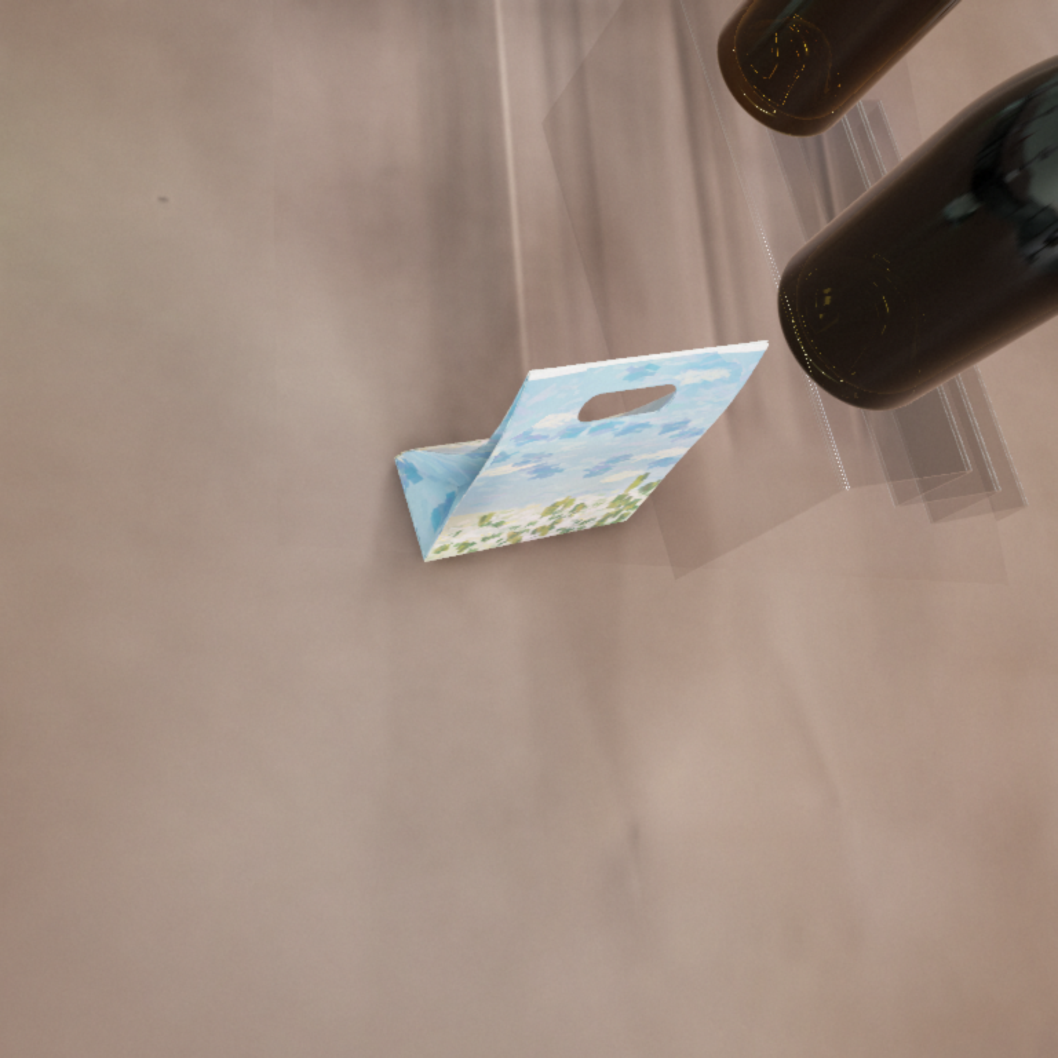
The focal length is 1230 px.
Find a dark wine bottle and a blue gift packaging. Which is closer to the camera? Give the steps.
Dark wine bottle: pixel (978, 277), depth ~ 45.9 cm
Blue gift packaging: pixel (564, 484), depth ~ 59.0 cm
Comparison: 45.9 < 59.0
Answer: dark wine bottle
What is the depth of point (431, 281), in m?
0.67
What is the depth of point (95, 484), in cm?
55.9
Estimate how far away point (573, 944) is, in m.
0.58
